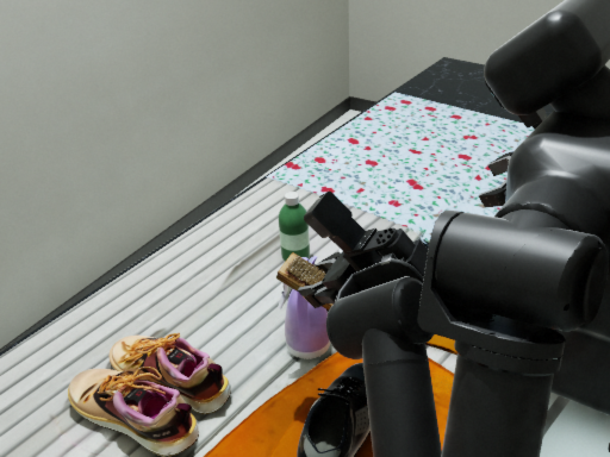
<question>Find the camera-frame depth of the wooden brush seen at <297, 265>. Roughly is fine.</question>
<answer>~1.01 m.</answer>
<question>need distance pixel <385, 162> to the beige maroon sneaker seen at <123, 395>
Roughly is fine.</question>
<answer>~1.00 m.</answer>
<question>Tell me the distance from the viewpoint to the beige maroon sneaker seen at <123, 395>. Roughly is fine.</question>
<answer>~1.06 m.</answer>
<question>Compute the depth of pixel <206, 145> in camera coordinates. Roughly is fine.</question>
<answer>~2.88 m.</answer>
